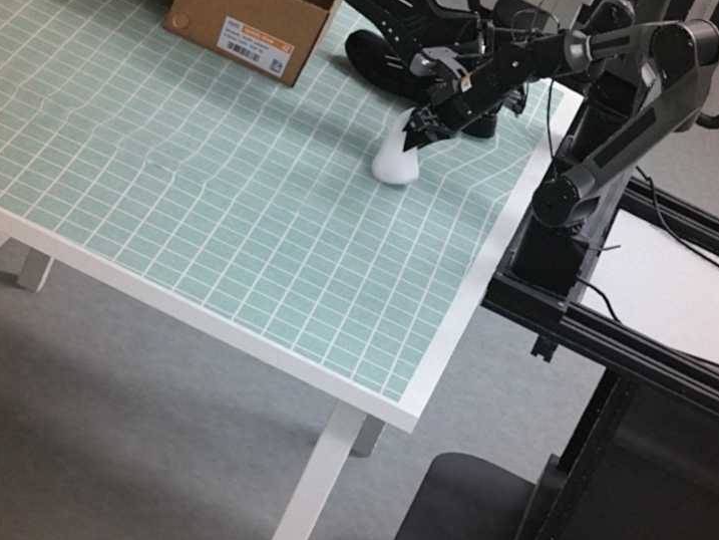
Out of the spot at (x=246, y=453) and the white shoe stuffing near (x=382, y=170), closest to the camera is the white shoe stuffing near (x=382, y=170).
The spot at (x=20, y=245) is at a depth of 5.30 m.
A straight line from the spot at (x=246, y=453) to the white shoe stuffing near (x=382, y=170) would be 0.94 m long.
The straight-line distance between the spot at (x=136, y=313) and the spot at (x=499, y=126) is 0.96 m.
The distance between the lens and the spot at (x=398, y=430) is 5.27 m.
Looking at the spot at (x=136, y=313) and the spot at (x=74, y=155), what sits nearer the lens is the spot at (x=74, y=155).
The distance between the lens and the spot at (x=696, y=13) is 4.18 m.
